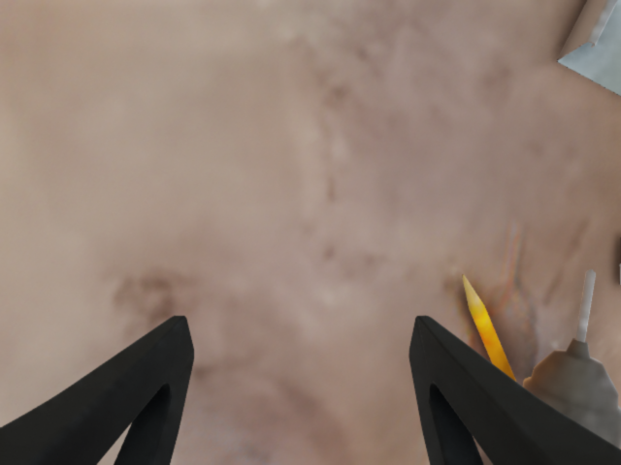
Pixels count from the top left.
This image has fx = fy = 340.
Find which of the yellow pencil and the spot at (17, 111) is closer to the robot's fingertips. Return JSON.
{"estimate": "yellow pencil"}

State the gripper-frame displacement from the fingertips to the spot at (608, 67). Measure in m. Return JSON. Positive means right and down and forward.
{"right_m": 0.155, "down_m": -0.052, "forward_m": 0.131}

Check whether the spot at (350, 217) lies right of the TCP. Return JSON.
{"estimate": true}

How much reach is still needed along the approach axis to get level with the spot at (350, 217) (m)? Return JSON.
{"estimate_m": 0.092}

